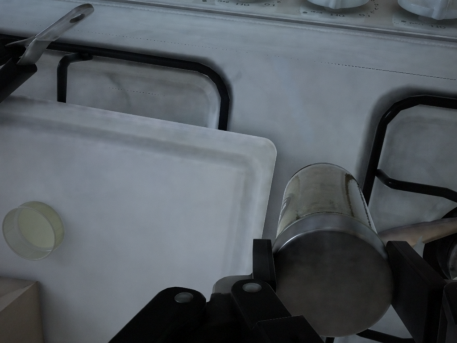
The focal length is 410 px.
How far are the pincers' tips from the shallow translucent container at (27, 225)?
A) 6.0 in
B) 9.3 in
-> B) 9.3 in
Hey, is the stove grate at (84, 54) within 4 in of your fingertips right now?
A) Yes
B) No
-> B) No
